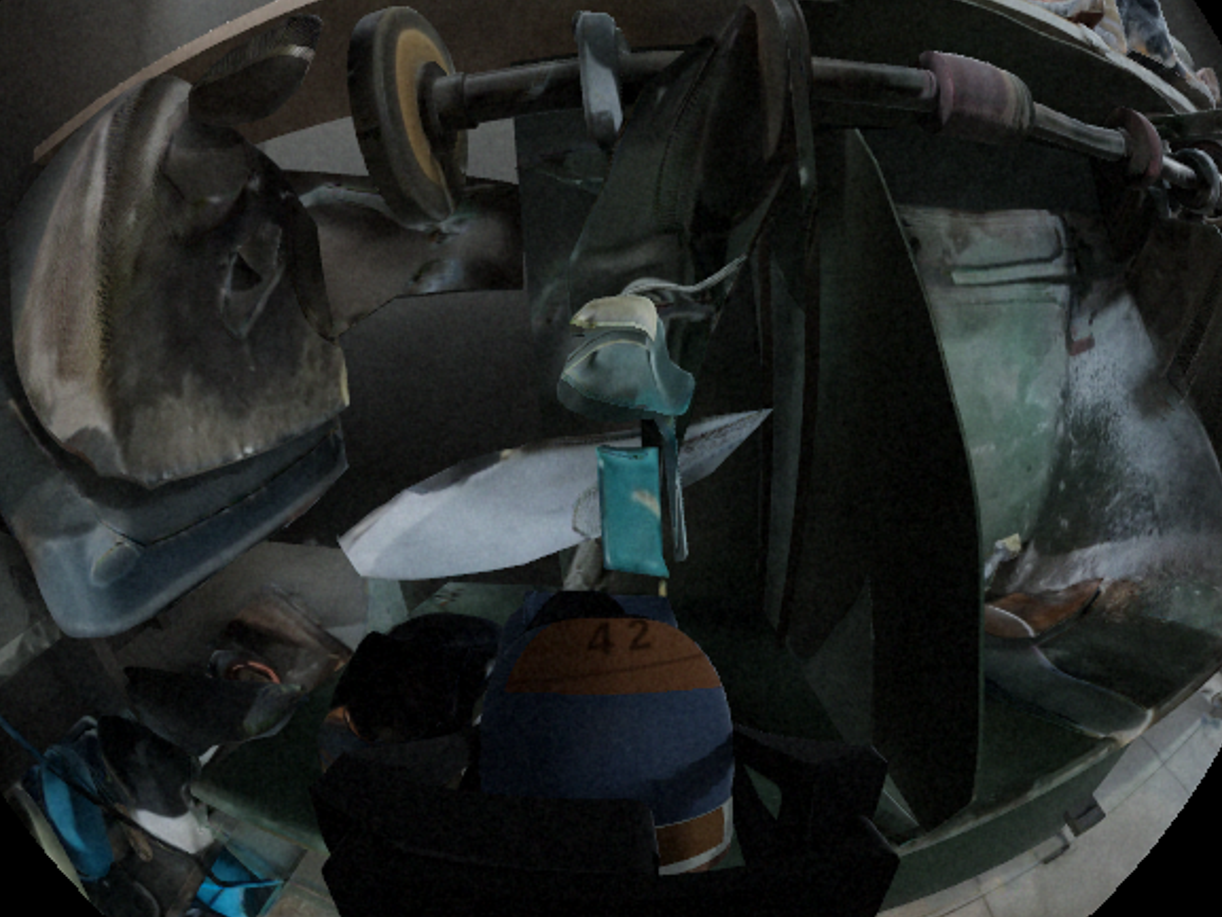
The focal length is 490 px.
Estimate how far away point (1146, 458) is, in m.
0.321
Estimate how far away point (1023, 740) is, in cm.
18.1
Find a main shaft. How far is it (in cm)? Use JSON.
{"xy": [509, 94], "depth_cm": 29.7}
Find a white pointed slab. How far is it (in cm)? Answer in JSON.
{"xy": [553, 511], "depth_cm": 49.0}
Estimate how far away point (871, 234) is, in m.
0.246
